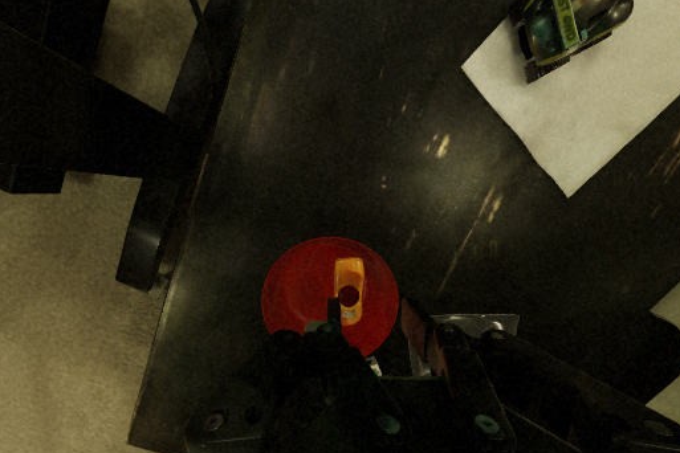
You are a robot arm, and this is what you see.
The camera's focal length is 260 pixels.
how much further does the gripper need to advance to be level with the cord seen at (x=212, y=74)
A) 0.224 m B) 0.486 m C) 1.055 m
A)
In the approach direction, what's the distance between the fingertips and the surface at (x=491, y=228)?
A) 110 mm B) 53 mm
A)
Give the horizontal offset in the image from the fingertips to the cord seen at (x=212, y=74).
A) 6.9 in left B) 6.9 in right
A)
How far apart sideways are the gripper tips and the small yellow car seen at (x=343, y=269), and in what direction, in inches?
0.4 in left
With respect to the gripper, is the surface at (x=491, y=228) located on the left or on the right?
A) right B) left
A)
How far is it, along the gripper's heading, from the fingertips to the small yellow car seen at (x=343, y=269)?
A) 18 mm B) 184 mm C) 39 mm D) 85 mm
D)
